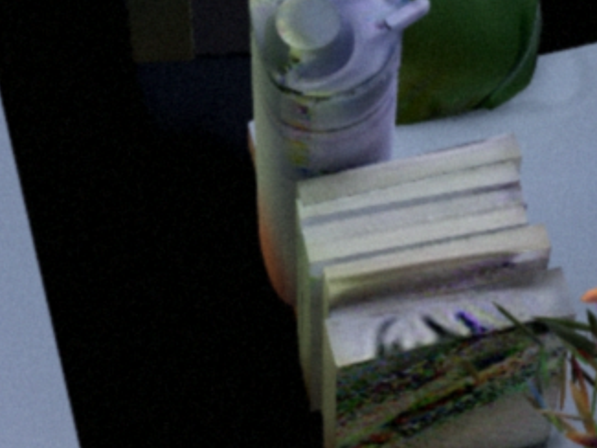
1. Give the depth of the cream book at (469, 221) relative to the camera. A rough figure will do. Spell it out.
forty-three inches
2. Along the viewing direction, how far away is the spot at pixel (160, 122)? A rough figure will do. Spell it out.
eighty-five inches
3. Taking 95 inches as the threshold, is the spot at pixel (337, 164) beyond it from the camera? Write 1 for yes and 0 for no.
0
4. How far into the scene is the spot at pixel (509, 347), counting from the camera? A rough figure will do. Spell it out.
forty-four inches
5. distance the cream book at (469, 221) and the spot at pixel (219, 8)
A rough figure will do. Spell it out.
forty-one inches
